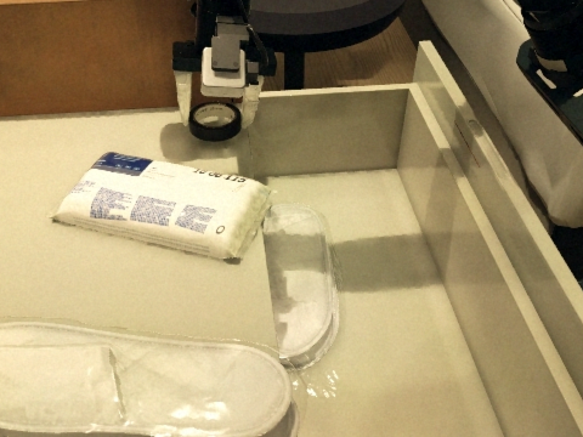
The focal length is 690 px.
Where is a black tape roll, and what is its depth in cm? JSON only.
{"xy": [226, 109], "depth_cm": 82.7}
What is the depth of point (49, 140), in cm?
82.4
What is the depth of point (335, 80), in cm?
212.0
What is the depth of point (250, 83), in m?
0.676
